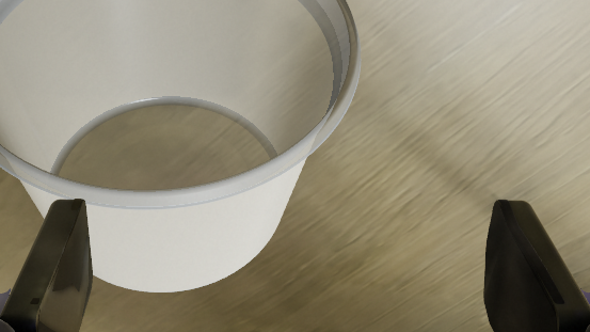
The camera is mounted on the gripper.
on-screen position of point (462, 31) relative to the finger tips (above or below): Above.
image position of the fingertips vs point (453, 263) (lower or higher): Higher.
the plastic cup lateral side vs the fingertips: Left.
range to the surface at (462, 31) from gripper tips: 16 cm.
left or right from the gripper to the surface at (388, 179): Right.
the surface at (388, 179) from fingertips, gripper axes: 5 cm to the right, 8 cm down, 16 cm forward.
